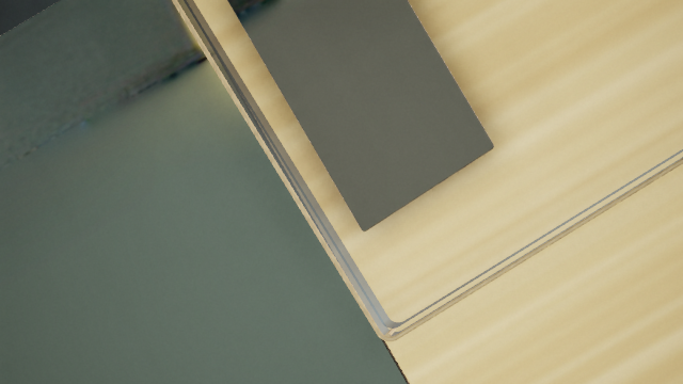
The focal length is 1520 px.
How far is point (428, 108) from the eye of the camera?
0.400 m

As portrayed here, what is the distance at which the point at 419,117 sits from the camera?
0.400 meters

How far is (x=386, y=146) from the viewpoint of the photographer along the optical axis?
400mm

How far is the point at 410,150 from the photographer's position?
0.400 metres

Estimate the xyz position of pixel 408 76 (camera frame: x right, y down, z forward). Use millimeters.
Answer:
(18, -31, 401)

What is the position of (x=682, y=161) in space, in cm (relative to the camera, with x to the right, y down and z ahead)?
(7.8, -0.7, 34.8)

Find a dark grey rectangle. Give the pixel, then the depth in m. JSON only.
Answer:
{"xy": [376, 49], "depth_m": 0.402}

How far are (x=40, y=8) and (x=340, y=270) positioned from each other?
14.8 cm

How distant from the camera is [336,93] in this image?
40.2 centimetres

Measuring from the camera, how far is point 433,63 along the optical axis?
0.401 meters

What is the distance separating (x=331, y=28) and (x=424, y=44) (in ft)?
0.082

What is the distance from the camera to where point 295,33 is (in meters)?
0.403

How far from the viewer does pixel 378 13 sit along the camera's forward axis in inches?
15.84

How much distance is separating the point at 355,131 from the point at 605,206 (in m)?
0.080

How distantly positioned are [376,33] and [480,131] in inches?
1.50
